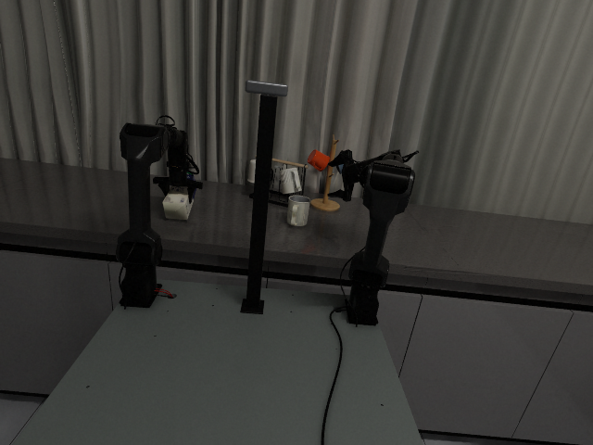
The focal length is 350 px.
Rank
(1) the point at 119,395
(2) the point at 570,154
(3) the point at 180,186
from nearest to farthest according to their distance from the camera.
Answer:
(1) the point at 119,395
(3) the point at 180,186
(2) the point at 570,154

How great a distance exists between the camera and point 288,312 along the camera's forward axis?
942 mm

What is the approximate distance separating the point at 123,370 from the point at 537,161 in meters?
1.862

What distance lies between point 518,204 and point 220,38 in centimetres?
158.6

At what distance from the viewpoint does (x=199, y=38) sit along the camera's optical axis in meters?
1.467

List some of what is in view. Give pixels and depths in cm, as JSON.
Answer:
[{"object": "orange mug", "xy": [321, 161], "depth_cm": 143.7}, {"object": "white ribbed mug", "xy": [288, 180], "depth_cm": 141.1}, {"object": "wooden mug tree", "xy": [323, 206], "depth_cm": 150.1}, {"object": "cup", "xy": [296, 219], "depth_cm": 127.9}]

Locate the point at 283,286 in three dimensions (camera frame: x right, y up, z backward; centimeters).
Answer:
(-4.5, -21.2, -117.0)

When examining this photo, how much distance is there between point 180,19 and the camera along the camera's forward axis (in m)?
1.468

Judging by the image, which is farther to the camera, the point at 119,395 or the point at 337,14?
the point at 337,14

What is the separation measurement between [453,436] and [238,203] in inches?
53.70

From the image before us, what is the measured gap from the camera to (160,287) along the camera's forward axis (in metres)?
0.959

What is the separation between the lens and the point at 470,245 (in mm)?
1317

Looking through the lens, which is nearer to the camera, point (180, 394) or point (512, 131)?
point (180, 394)

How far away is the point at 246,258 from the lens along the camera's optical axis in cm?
110.5

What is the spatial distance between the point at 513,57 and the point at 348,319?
136.3 cm

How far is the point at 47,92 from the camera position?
5.150 ft

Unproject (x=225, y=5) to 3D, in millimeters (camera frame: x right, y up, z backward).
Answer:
(-282, 866, -1396)

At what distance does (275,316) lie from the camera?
0.921 meters
